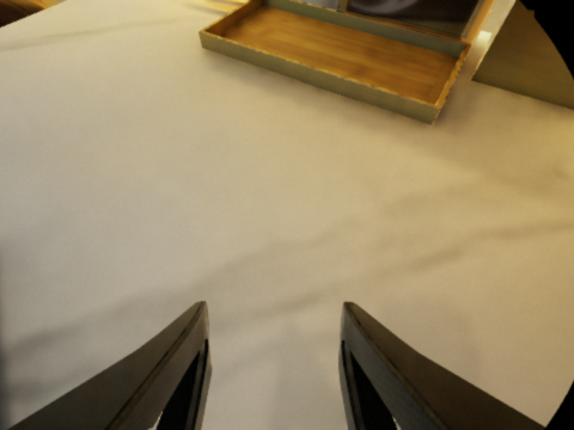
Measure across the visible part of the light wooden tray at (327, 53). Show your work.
Actual span ≈ 28.1 cm
Edge pixels: (231, 11), (452, 84)
Span in the image = √((452 - 231)² + (84 - 11)²) = 233 px
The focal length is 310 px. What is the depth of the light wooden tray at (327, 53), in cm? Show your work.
Distance from the camera = focal length × actual span / span in the image = 310 × 28.1 / 233 = 37.4 cm
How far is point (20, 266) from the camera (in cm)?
20.9
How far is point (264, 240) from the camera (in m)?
0.22
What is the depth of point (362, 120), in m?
0.30
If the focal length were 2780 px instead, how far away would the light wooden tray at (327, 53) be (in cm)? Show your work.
Distance from the camera = focal length × actual span / span in the image = 2780 × 28.1 / 233 = 335.3 cm
